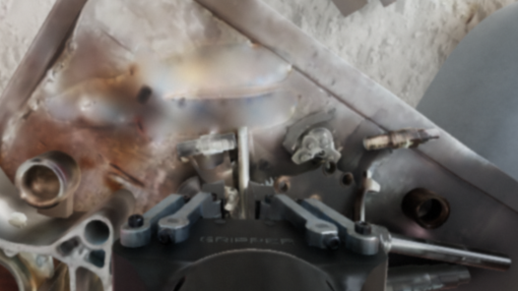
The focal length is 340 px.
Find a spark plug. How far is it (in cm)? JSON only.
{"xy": [404, 139], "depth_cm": 26.5}
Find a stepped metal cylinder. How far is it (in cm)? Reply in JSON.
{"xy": [410, 280], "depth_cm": 27.4}
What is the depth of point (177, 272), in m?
0.095
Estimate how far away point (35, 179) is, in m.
0.271
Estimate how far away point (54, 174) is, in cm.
27.3
